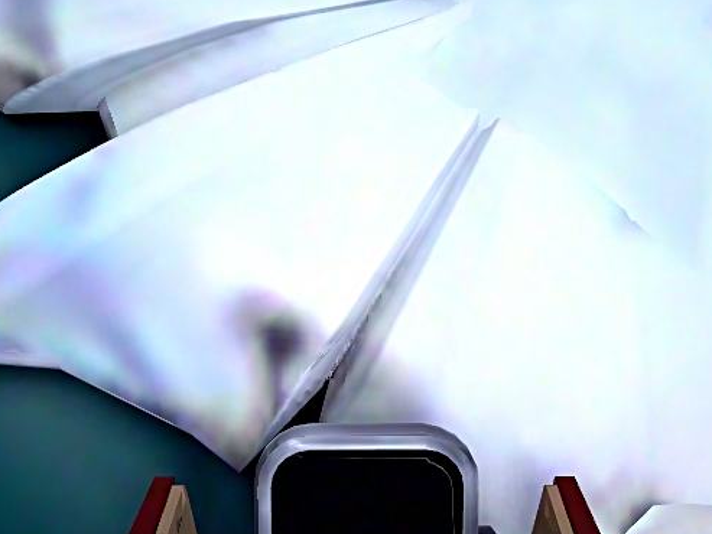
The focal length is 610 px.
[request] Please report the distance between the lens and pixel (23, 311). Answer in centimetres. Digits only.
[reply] 12.3
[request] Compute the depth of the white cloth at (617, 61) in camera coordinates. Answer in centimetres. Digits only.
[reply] 12.9
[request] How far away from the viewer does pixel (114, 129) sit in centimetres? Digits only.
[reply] 14.5
